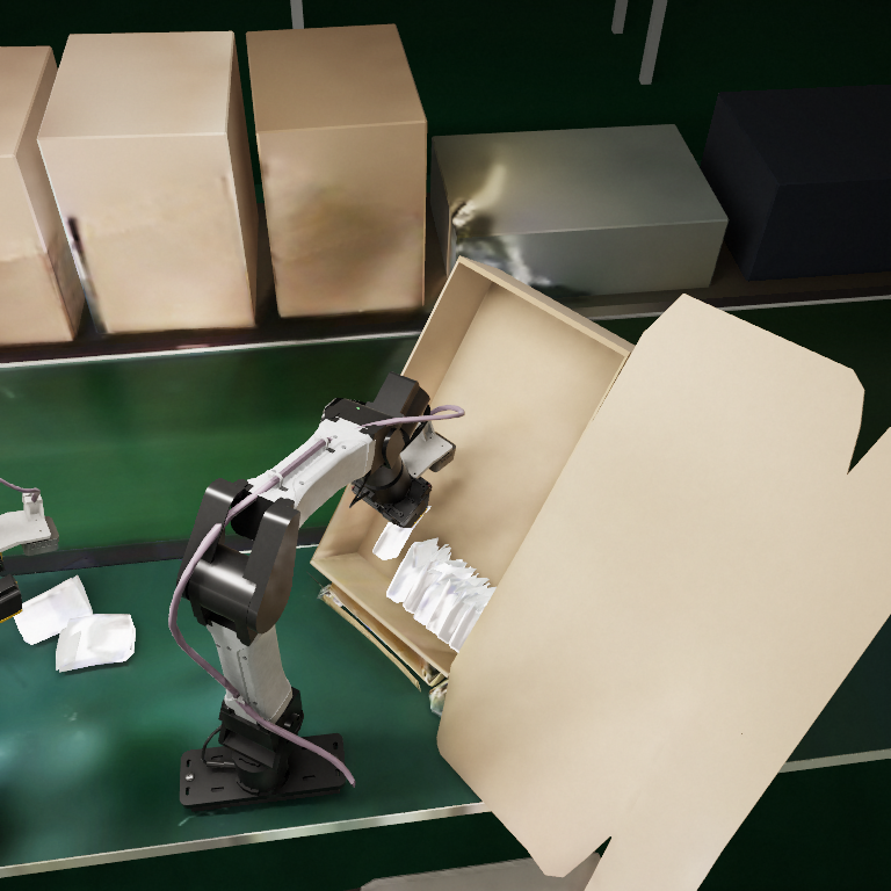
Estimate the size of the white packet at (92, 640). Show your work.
Real size ≈ 10.2 cm
Opposite edges: (57, 646), (135, 633)
Size in pixels = √((135 − 57)² + (646 − 633)²) = 79 px
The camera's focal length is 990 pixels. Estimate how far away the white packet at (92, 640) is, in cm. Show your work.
Distance from the camera = focal length × real size / size in pixels = 990 × 10.2 / 79 = 127.8 cm
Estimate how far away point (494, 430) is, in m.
1.345
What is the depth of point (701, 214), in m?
1.810
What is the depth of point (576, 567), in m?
1.163
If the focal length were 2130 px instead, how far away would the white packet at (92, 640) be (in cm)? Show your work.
Distance from the camera = focal length × real size / size in pixels = 2130 × 10.2 / 79 = 275.0 cm
